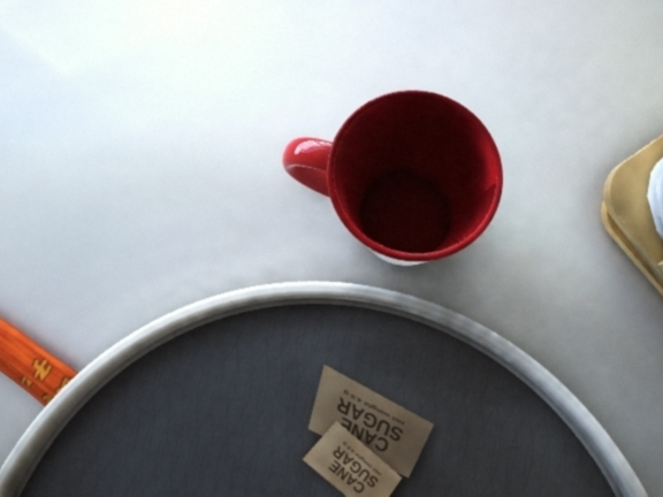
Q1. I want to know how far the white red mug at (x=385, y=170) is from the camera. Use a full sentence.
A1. Relative to the camera, the white red mug at (x=385, y=170) sits at a depth of 313 mm.

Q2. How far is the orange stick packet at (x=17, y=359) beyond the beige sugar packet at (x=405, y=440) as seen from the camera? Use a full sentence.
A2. The orange stick packet at (x=17, y=359) is farther from the camera than the beige sugar packet at (x=405, y=440) by 55 mm.

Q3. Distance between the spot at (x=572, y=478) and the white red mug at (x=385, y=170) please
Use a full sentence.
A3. Going straight from the spot at (x=572, y=478) to the white red mug at (x=385, y=170) covers 236 mm.

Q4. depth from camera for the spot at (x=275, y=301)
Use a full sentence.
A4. In this image, the depth of the spot at (x=275, y=301) is roughly 305 mm.

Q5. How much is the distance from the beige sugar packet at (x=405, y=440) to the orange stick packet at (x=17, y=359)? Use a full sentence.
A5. The distance of the beige sugar packet at (x=405, y=440) from the orange stick packet at (x=17, y=359) is about 283 mm.

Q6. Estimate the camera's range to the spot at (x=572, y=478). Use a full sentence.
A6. Seen from the camera, the spot at (x=572, y=478) lies at a depth of 268 mm.

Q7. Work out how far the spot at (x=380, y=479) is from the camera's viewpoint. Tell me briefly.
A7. The spot at (x=380, y=479) is at a depth of 278 mm.

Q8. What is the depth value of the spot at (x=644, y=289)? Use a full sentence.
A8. The distance between the lens and the spot at (x=644, y=289) is 295 mm.

